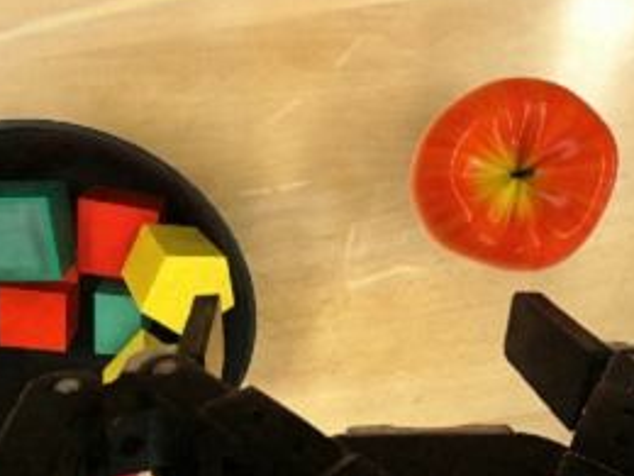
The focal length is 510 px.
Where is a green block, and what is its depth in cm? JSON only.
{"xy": [8, 250], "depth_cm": 22.1}
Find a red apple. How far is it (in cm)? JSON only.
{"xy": [479, 196], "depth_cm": 19.9}
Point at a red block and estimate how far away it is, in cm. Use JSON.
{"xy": [103, 233], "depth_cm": 24.0}
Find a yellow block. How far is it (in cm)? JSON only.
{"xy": [171, 262], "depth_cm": 20.7}
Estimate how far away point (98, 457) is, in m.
0.101
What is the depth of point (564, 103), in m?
0.192
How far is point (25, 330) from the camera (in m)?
0.258
